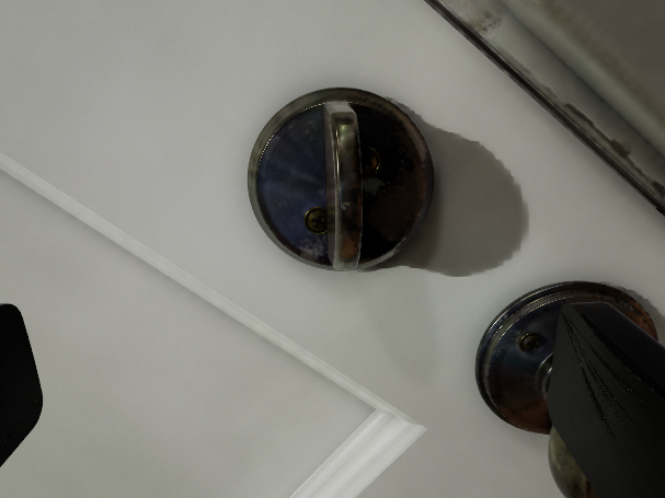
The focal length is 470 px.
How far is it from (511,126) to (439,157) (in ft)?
0.081

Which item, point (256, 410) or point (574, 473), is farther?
point (256, 410)

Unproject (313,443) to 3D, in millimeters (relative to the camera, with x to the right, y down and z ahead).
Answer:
(-9, 91, 224)

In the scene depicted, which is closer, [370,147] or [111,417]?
[370,147]

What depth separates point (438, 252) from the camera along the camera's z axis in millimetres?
171

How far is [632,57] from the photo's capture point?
0.126 m

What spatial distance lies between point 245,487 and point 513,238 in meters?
0.175

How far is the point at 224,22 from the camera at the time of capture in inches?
5.68

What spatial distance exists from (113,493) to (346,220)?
203 millimetres

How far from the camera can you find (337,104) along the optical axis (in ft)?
0.445

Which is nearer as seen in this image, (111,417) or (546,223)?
(546,223)

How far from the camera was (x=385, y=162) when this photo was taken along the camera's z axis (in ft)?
0.490

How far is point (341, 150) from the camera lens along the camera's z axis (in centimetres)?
12.4

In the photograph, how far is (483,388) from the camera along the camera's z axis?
18.5 cm

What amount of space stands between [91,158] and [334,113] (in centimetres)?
8.8

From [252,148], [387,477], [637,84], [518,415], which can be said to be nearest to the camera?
[637,84]

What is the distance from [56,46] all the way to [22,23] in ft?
0.037

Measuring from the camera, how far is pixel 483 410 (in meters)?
0.196

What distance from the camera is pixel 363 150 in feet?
0.483

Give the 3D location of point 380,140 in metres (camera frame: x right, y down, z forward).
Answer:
(0.015, -0.034, 0.147)

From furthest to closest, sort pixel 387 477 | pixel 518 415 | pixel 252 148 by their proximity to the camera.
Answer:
pixel 387 477 → pixel 518 415 → pixel 252 148

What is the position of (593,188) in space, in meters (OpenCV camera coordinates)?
(0.089, -0.021, 0.161)

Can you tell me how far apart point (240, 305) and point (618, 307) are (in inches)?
5.38
